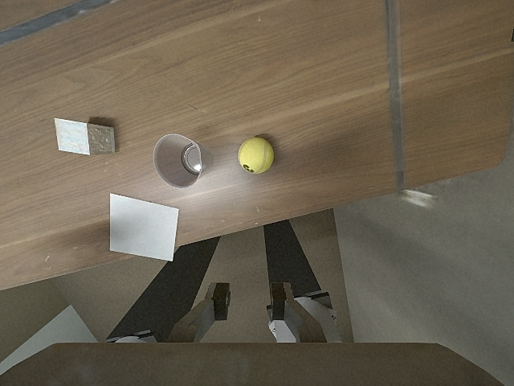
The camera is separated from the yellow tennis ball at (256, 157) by 27.2cm.
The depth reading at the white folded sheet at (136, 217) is 36.7cm.
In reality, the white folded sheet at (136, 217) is 15.0cm wide.
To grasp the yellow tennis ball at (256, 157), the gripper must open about 6.3cm.
